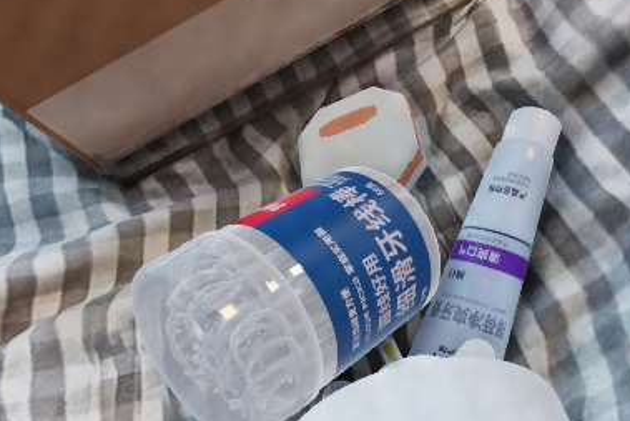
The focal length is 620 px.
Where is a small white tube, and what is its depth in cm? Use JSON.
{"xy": [487, 247], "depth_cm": 22.7}
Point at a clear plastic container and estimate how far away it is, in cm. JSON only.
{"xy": [369, 242], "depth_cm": 20.0}
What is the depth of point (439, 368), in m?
0.155
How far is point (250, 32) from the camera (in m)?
0.251
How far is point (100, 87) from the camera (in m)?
0.237
